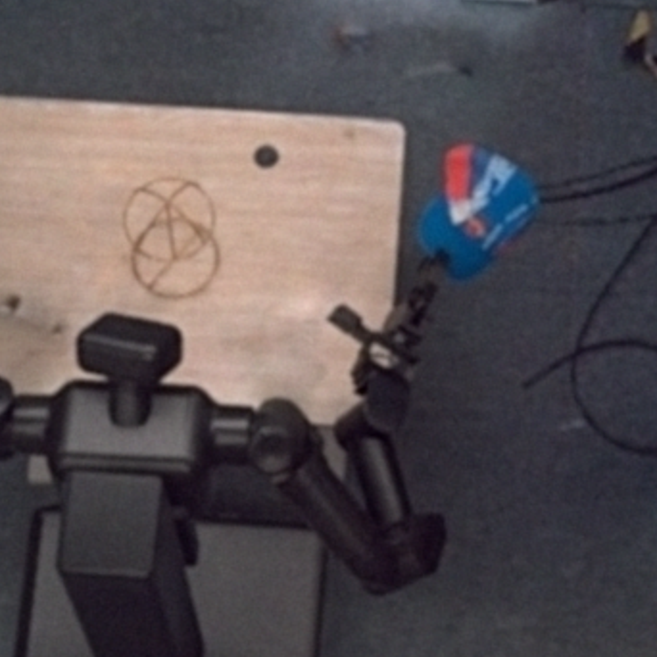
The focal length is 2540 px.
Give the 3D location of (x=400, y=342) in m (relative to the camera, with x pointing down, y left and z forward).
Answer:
(0.024, -0.121, 4.278)

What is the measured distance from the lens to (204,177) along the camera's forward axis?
466.7 centimetres

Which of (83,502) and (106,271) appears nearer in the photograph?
(83,502)

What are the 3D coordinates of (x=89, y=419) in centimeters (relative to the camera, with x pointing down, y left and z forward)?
(14.2, 37.3, 396.8)

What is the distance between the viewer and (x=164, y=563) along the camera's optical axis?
3911 millimetres

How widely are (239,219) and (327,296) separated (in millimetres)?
221

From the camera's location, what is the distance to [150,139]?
15.412ft

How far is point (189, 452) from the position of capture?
3.941 meters

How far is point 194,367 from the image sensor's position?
4530 mm

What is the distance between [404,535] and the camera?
414.2 cm

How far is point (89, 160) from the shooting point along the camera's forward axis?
4.684m

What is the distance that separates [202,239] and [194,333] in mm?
222

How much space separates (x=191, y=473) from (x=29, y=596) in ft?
3.079

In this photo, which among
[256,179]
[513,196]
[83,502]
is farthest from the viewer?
[256,179]

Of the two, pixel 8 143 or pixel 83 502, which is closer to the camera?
pixel 83 502

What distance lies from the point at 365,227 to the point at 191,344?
38.6 centimetres

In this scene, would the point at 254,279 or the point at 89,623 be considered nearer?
the point at 89,623

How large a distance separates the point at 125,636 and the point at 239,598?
674 millimetres

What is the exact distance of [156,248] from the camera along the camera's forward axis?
15.145 ft

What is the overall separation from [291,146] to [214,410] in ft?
2.756

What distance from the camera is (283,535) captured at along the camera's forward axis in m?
4.796

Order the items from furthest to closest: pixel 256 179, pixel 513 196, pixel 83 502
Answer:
1. pixel 256 179
2. pixel 513 196
3. pixel 83 502

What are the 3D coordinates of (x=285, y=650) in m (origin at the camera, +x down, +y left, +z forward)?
(0.598, 0.081, 4.713)
